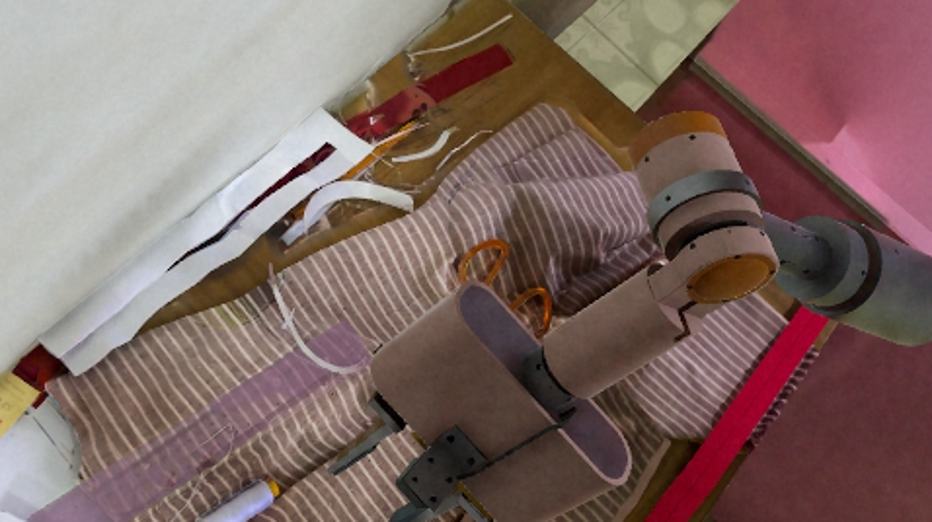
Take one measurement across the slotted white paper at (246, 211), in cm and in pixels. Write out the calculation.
Physical span ≈ 29.9 cm
Opposite edges: (38, 340), (362, 140)
Apparent span = √((362 - 38)² + (340 - 140)²) = 381 px
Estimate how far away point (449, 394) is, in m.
0.69
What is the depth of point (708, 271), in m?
0.60
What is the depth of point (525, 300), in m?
0.94
